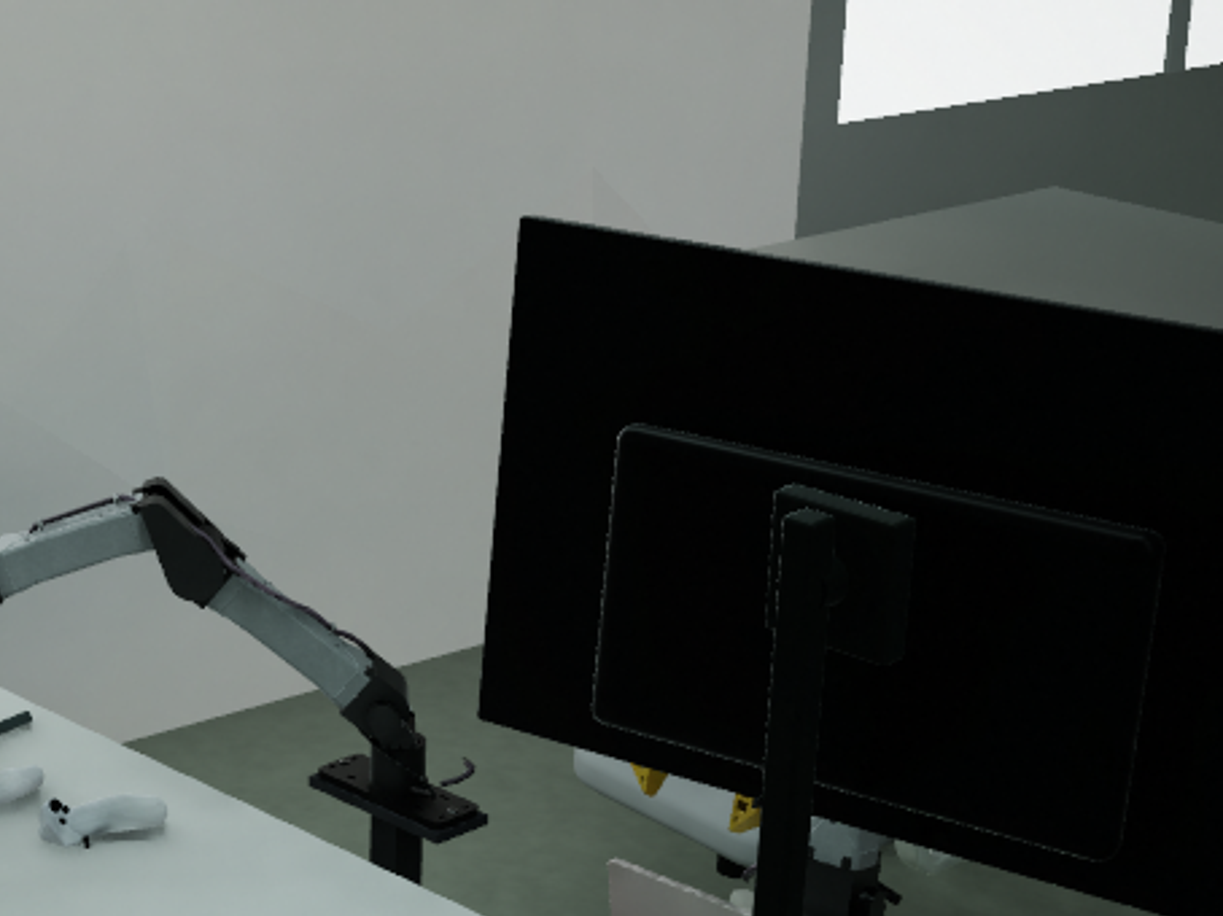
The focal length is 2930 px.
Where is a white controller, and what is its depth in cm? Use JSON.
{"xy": [60, 831], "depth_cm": 317.6}
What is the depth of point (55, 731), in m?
3.479
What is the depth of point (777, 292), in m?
1.976
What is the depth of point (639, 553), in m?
2.052
